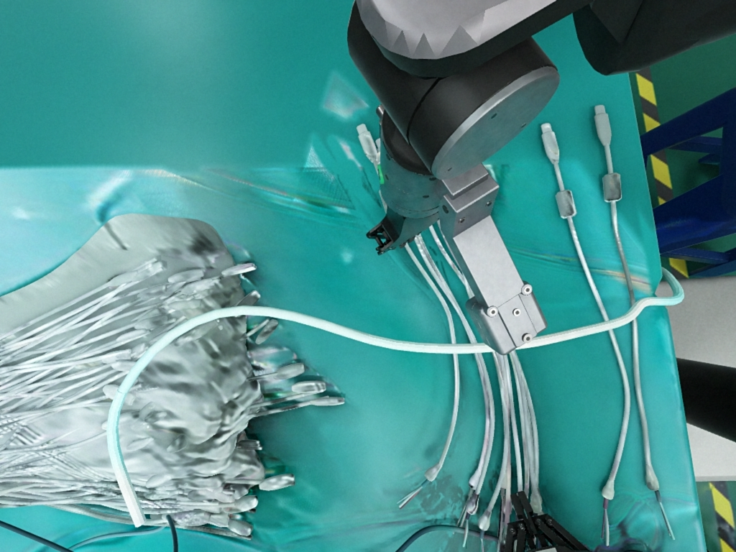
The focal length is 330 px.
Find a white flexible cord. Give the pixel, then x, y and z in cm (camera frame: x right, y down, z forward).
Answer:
(451, 348), at (8.0, 7.0, 31.5)

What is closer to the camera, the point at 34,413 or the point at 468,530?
the point at 468,530

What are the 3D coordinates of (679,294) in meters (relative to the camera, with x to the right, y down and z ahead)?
(0.352, 0.021, 0.370)

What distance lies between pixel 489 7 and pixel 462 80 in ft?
0.10

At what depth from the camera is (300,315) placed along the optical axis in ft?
1.04

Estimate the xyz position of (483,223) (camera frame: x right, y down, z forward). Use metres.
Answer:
(0.075, -0.034, 0.213)

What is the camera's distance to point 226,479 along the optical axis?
0.41 metres

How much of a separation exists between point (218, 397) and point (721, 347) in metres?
1.10

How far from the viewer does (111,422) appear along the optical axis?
31.2 cm

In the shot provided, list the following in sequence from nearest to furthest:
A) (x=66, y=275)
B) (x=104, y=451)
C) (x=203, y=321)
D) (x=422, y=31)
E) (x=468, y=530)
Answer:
(x=422, y=31)
(x=203, y=321)
(x=468, y=530)
(x=104, y=451)
(x=66, y=275)

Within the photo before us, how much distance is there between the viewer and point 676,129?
84.4 cm

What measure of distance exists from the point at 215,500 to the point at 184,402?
0.426 ft

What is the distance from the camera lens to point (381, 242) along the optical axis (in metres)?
0.35

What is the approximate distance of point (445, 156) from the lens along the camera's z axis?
13.0 centimetres

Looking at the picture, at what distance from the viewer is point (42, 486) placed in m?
0.41

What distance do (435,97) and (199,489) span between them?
19.27 inches

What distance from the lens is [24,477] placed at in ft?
1.35

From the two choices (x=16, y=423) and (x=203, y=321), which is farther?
(x=16, y=423)
